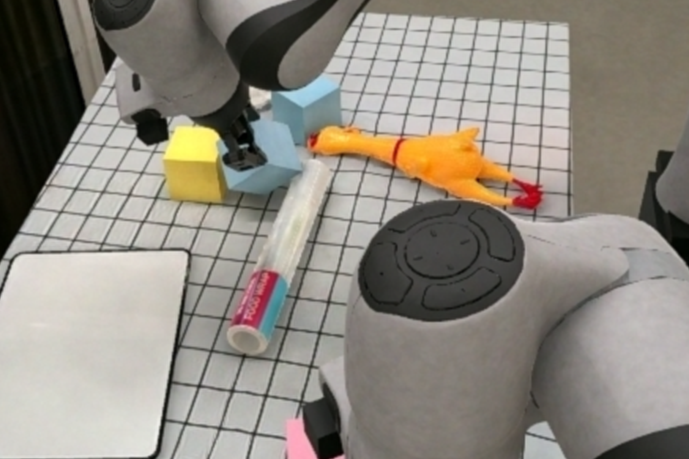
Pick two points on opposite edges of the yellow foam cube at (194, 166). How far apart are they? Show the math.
Actual span ≈ 9.9 cm
Edge pixels: (194, 127), (194, 201)
Apparent span = 201 − 127 = 74 px
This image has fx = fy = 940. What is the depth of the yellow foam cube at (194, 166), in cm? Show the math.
Distance from the camera = focal length × actual span / apparent span = 940 × 9.9 / 74 = 125.8 cm
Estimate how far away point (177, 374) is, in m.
1.027
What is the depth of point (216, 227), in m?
1.210
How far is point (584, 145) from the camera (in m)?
2.479
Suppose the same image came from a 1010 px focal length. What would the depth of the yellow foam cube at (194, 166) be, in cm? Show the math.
Distance from the camera = focal length × actual span / apparent span = 1010 × 9.9 / 74 = 135.1 cm
